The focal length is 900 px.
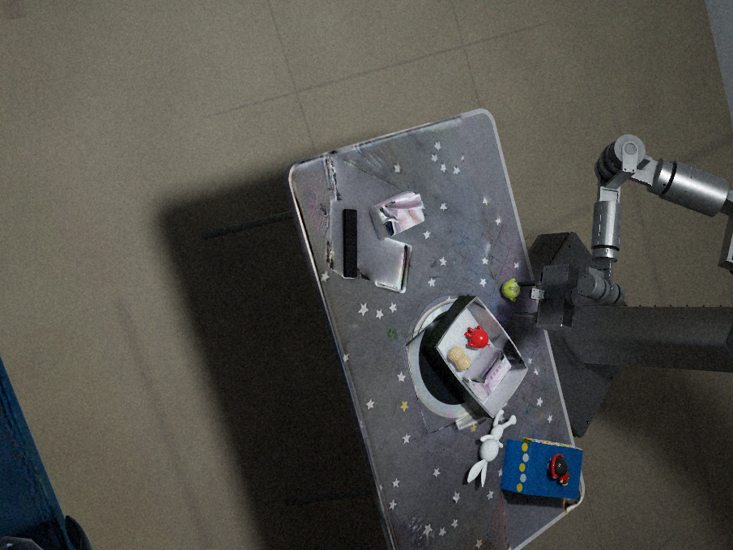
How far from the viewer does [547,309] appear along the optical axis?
7.554ft

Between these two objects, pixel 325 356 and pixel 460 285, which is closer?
pixel 460 285

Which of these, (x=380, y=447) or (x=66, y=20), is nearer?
(x=380, y=447)

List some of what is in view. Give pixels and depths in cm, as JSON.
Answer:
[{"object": "white plush rabbit", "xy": [489, 449], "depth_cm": 241.0}, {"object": "pink tissue pack", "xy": [401, 205], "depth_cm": 221.4}, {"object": "black remote control", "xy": [347, 256], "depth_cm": 218.6}]

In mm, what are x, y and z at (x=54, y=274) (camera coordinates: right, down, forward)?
(-857, -3, 2518)

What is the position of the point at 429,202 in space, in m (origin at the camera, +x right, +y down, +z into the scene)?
(0.167, -0.192, 2.363)

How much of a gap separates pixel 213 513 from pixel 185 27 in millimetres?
1483

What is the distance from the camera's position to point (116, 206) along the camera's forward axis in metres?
2.623

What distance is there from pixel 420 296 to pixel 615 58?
7.106 feet

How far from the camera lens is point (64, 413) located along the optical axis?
2.525 meters

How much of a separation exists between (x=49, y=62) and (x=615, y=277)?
250.5 centimetres

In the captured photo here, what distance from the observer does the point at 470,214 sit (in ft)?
8.032

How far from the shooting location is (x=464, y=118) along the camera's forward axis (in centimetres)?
244.3

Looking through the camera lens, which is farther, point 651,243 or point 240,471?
point 651,243

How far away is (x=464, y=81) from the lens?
3432 millimetres

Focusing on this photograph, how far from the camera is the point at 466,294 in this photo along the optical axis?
243.0cm

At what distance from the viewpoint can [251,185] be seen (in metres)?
2.882

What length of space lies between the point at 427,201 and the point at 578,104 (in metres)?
1.730
